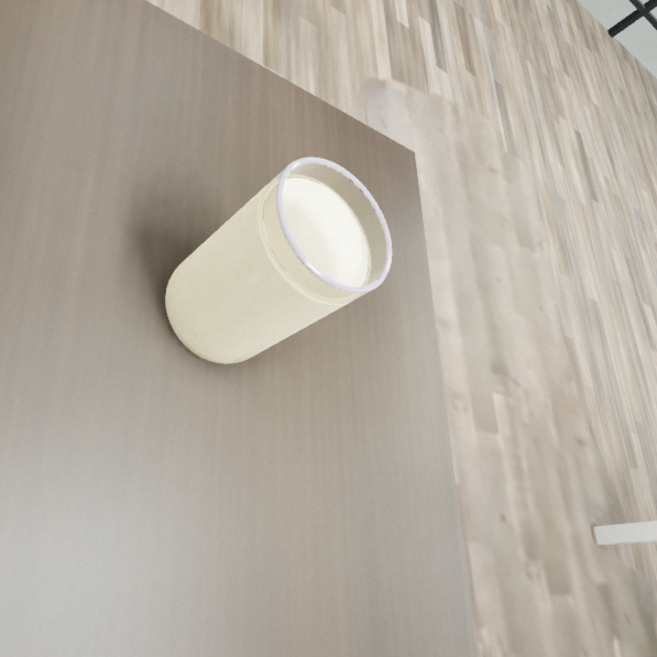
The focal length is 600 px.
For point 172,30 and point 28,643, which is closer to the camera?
point 28,643

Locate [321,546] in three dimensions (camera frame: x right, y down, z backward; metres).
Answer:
(-0.003, 0.093, -0.256)

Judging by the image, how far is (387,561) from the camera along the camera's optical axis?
277mm

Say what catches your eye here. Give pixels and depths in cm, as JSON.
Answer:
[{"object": "cream cylinder candle", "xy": [320, 243], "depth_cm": 21.0}]

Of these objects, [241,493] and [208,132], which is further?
[208,132]

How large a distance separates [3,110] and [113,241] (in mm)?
65

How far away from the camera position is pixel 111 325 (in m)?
0.228

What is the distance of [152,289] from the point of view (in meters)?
0.245

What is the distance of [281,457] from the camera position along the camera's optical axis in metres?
0.258

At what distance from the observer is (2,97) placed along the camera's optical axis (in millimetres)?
231

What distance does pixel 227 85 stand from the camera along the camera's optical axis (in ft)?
1.040

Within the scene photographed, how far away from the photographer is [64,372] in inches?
8.25

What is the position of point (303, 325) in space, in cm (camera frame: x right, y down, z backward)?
(-0.9, -0.1, -22.1)

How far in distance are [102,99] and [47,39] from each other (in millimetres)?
33

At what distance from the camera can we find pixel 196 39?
12.36 inches

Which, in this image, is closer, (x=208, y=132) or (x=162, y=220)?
(x=162, y=220)

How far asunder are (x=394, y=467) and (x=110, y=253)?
0.553 ft

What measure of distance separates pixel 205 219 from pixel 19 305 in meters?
0.096
